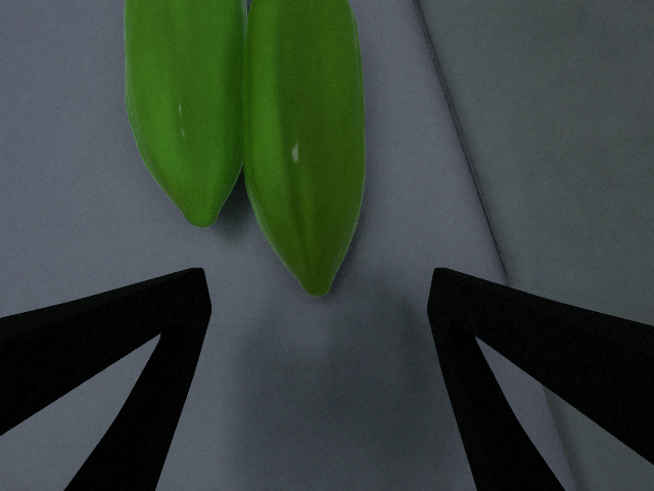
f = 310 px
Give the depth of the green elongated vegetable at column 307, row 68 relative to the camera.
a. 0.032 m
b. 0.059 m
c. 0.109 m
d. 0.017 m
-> c
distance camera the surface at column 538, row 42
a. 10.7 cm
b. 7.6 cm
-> a
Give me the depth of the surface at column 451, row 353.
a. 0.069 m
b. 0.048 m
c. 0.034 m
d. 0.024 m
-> a
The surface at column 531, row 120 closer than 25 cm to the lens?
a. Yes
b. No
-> a
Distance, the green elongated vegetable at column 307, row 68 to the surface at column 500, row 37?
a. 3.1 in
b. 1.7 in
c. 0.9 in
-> a
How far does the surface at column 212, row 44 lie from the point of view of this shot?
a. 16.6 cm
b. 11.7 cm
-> b
